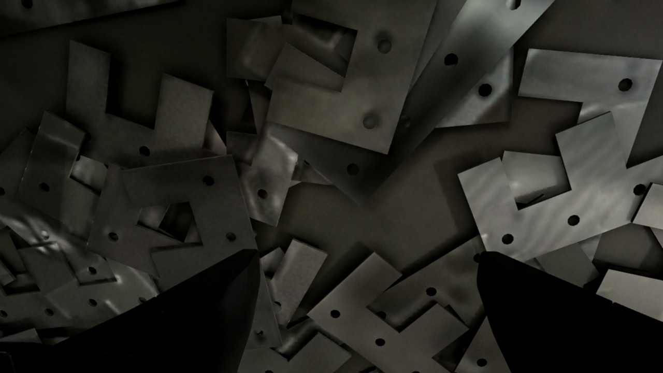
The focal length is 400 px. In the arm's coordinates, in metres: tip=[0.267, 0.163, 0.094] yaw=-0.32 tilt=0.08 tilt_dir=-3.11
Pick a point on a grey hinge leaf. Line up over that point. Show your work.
Grey hinge leaf: at (313, 112)
Spot straight below the gripper: (369, 193)
Gap right in the image ≈ -0.023 m
Gap up in the image ≈ 0.034 m
Image right, in the arm's axes = (cos(yaw), sin(yaw)) = (cos(-0.32), sin(-0.32)) = (0.949, -0.315)
Image up, in the arm's axes = (-sin(yaw), cos(yaw)) = (0.315, 0.949)
Move = gap right * image right + gap up * image up = -0.023 * (0.949, -0.315) + 0.034 * (0.315, 0.949) = (-0.011, 0.040) m
Target = tip + move = (0.267, 0.163) + (-0.011, 0.040) = (0.256, 0.203) m
Distance to move = sqrt((-0.011)^2 + 0.040^2) = 0.041 m
Lined up already (within 0.02 m)? 0.041 >= 0.02, so no
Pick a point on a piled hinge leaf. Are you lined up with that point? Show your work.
Piled hinge leaf: at (58, 143)
Spot straight below the gripper: (369, 193)
Gap right in the image ≈ -0.134 m
Gap up in the image ≈ 0.017 m
Image right, in the arm's axes = (cos(yaw), sin(yaw)) = (cos(-0.32), sin(-0.32)) = (0.949, -0.315)
Image up, in the arm's axes = (-sin(yaw), cos(yaw)) = (0.315, 0.949)
Move = gap right * image right + gap up * image up = -0.134 * (0.949, -0.315) + 0.017 * (0.315, 0.949) = (-0.122, 0.058) m
Target = tip + move = (0.267, 0.163) + (-0.122, 0.058) = (0.145, 0.221) m
Distance to move = sqrt((-0.122)^2 + 0.058^2) = 0.135 m
Lined up (within 0.02 m)? 0.135 >= 0.02, so no
